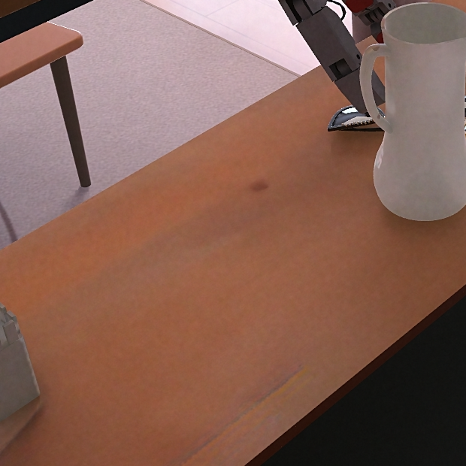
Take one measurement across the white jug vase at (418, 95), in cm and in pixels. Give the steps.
True size ≈ 21.8 cm
Edges: (413, 220), (423, 2)
Size in pixels = √((423 - 413)² + (220 - 2)²) = 218 px
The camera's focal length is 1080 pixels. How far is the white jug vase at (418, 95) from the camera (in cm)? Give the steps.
Depth = focal length · true size / size in pixels = 1080 · 21.8 / 218 = 108.0 cm
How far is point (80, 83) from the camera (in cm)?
294.1
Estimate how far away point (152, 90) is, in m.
2.887
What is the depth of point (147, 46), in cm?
307.9
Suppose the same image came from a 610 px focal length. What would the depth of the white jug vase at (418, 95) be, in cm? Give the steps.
Depth = focal length · true size / size in pixels = 610 · 21.8 / 218 = 61.0 cm
